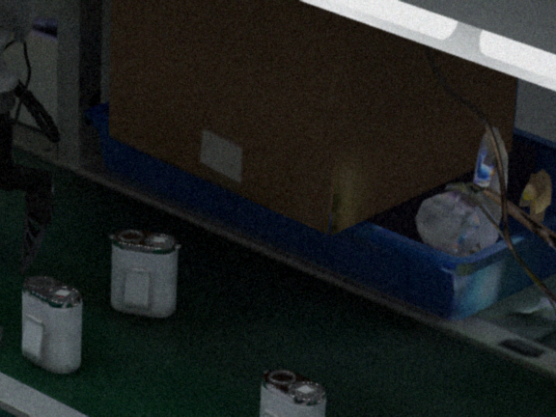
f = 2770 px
Operator: Say the depth of the surface at (433, 209). Give it in metres.
Robot: About 2.88 m
Operator: If you stretched a string from the thin curved cable at (504, 202) straight to the surface at (355, 258), how long would it be in metres?
Robot: About 0.25 m
Operator: How far does the camera sit from the thin curved cable at (504, 202) in metres?
Robot: About 2.74 m
